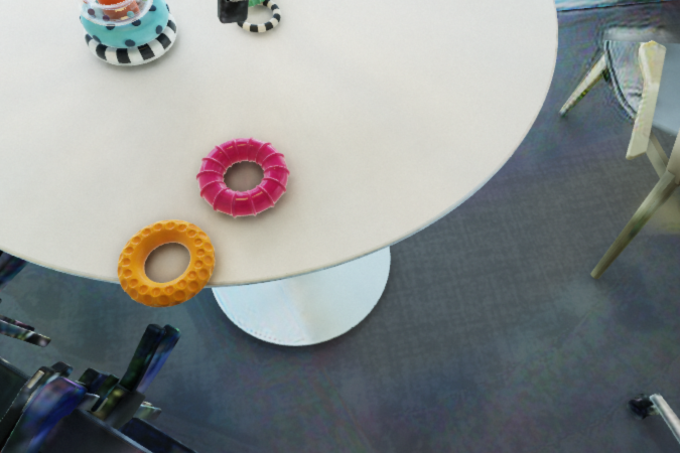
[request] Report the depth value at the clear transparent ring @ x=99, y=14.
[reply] The camera is 0.525 metres from the clear transparent ring @ x=99, y=14.
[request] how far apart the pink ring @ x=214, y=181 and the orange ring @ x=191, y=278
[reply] Close to 0.103 metres.
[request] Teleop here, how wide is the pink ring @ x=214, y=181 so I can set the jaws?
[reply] 0.092 metres or so.
